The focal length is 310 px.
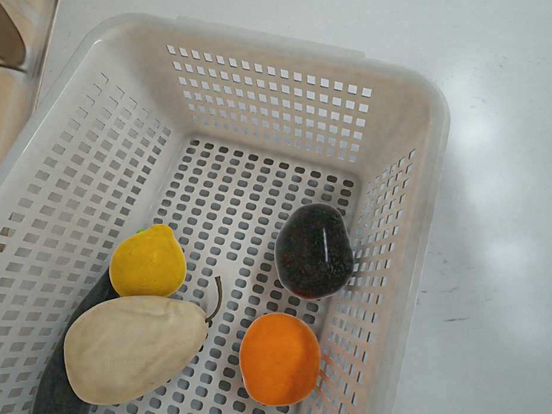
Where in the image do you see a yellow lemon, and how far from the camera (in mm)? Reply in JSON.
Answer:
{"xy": [164, 264], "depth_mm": 236}

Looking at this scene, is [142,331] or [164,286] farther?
[164,286]

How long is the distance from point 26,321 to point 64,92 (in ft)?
0.531

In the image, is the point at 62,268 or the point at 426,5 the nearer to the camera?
the point at 62,268

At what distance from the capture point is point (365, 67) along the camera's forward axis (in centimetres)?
19.8

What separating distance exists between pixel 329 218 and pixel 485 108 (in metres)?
0.211

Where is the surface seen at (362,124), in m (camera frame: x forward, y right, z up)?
(0.305, 0.088, 0.083)

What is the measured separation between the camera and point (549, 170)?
26.2 cm

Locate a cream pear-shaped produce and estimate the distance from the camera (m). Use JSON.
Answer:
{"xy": [116, 366], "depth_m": 0.197}

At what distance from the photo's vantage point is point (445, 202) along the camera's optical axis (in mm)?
269

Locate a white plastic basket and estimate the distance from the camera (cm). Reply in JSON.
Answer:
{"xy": [127, 45], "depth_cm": 24.9}

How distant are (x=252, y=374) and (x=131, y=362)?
2.91 inches

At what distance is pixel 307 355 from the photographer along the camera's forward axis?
0.676 feet

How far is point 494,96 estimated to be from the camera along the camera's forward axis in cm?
29.2

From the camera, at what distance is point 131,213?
0.291 m

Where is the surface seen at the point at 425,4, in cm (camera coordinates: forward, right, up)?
(33.9, 17.2, 23.1)

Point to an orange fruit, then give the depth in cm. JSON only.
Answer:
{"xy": [265, 362], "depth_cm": 20.4}

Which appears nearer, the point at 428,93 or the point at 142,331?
the point at 428,93

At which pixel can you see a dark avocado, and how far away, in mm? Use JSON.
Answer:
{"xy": [307, 258], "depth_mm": 210}

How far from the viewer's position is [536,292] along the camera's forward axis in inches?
9.25

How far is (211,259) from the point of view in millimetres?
286

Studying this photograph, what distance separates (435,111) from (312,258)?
12.1 cm
